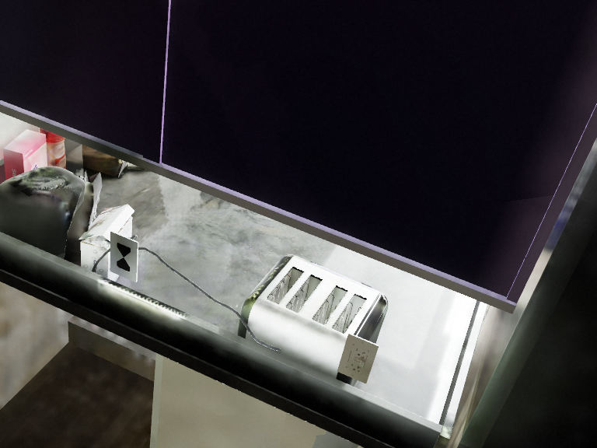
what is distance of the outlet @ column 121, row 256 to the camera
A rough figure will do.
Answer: About 1.5 m.
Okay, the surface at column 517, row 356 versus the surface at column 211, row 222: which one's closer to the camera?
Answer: The surface at column 517, row 356.
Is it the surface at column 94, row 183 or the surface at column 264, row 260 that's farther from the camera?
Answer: The surface at column 264, row 260.
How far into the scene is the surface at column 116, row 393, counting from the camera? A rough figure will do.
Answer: About 2.5 m.
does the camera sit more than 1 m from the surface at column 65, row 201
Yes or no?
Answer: Yes.
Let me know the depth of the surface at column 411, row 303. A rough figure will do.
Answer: About 1.9 m.
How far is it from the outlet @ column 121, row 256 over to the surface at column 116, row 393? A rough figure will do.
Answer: About 1.2 m.
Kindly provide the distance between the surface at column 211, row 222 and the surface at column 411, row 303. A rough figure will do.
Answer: About 0.6 m.
